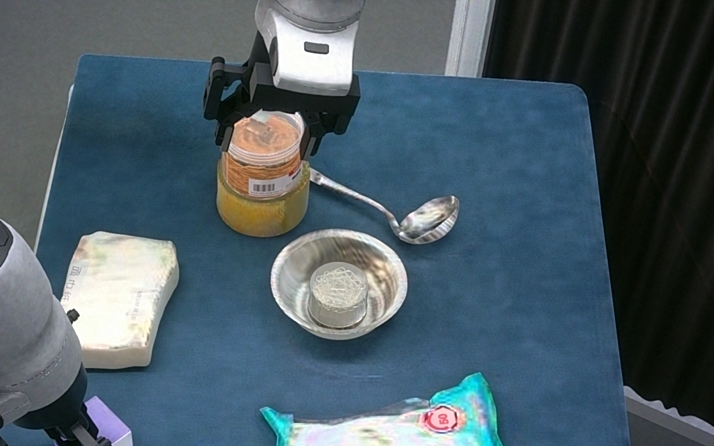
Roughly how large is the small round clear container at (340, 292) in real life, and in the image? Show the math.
Actual size ≈ 6.5 cm
Edge pixels: (336, 326), (340, 262)
Size in the image = √((340 − 336)² + (326 − 262)²) = 64 px
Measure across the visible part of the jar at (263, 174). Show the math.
Actual size ≈ 7.9 cm
Edge pixels: (223, 175), (301, 174)
Size in the image = √((301 − 223)² + (175 − 174)²) = 78 px
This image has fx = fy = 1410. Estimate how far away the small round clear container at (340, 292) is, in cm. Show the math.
Distance from the camera = focal length × actual size / size in the image = 1410 × 6.5 / 64 = 143.2 cm
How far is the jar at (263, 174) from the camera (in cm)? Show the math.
Distance from the camera = focal length × actual size / size in the image = 1410 × 7.9 / 78 = 142.8 cm
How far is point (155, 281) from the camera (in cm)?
137.3
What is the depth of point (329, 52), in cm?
117.3
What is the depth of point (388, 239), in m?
1.48
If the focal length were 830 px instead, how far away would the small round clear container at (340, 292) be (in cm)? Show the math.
Distance from the camera = focal length × actual size / size in the image = 830 × 6.5 / 64 = 84.3 cm
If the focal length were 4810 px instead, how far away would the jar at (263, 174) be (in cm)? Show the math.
Distance from the camera = focal length × actual size / size in the image = 4810 × 7.9 / 78 = 487.2 cm
